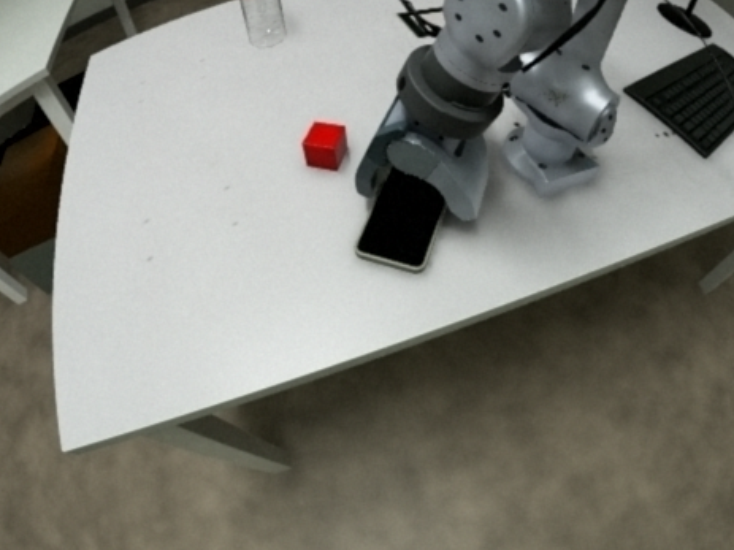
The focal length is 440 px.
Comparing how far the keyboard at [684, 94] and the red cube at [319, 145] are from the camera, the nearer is the red cube.
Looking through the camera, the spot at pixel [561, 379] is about 1109 mm away.
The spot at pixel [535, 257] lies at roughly 444 mm from the camera.
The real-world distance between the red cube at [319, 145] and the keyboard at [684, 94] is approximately 620 mm.
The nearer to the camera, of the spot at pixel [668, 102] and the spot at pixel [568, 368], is the spot at pixel [668, 102].
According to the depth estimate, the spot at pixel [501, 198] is 483 mm from the camera.
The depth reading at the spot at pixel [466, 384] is 1125 mm.
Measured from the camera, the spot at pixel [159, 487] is 1030 mm away.
